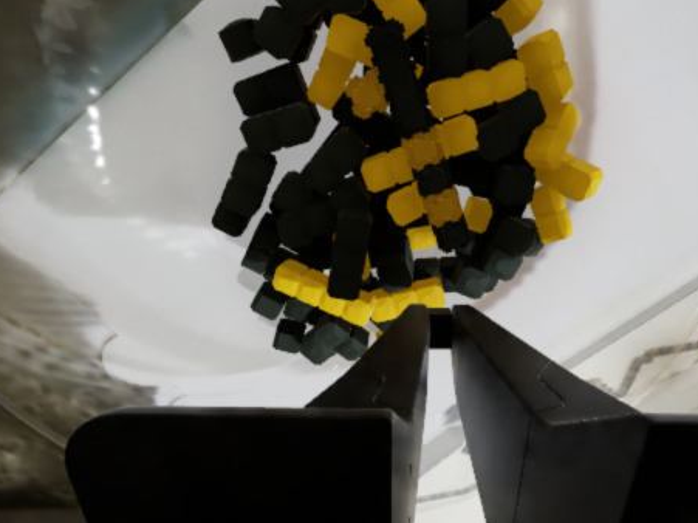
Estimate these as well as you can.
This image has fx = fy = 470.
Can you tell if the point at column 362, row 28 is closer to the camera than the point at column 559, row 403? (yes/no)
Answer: no
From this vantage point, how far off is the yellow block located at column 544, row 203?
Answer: ~11.5 centimetres
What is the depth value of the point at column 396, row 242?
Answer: ~12.7 centimetres
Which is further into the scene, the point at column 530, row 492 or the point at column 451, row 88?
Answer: the point at column 451, row 88
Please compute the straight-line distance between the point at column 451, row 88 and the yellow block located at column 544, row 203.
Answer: ~3.7 centimetres
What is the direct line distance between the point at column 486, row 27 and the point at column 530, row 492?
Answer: ~8.9 centimetres
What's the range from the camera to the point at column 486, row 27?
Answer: ~9.8 centimetres
